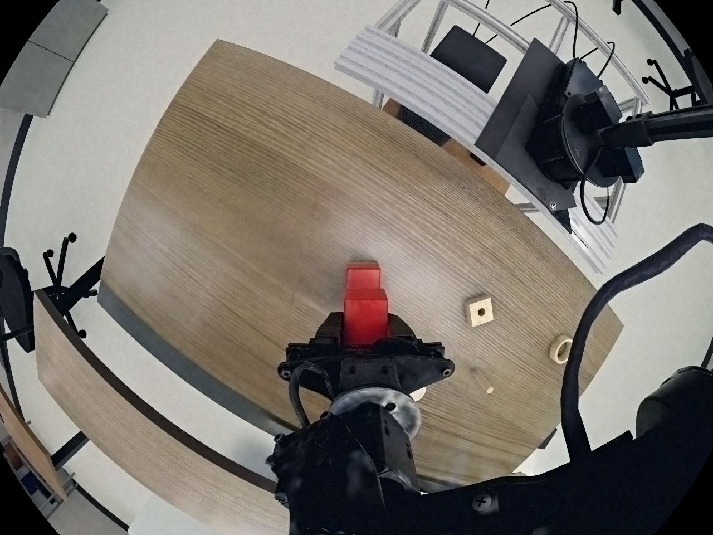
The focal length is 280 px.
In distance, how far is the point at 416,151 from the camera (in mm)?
283

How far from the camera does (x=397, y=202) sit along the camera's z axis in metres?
0.292

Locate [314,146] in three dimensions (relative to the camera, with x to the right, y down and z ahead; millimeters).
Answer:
(-46, -134, 282)

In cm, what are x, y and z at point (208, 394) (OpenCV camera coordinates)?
(-21.7, 18.5, 33.3)

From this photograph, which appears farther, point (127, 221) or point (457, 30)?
point (457, 30)

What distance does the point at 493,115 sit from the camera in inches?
10.89

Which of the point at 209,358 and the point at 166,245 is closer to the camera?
the point at 166,245

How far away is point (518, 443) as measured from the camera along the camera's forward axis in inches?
13.78

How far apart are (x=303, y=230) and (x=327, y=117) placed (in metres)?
0.132

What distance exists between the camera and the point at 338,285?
306 millimetres

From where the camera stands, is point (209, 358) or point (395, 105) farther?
point (395, 105)

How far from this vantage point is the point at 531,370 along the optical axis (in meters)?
0.327

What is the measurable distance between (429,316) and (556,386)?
0.274 meters

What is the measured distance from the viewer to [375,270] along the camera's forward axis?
0.245 m

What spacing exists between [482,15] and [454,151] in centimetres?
56.2

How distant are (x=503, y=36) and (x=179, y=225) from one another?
0.538m

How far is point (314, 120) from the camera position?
277 millimetres
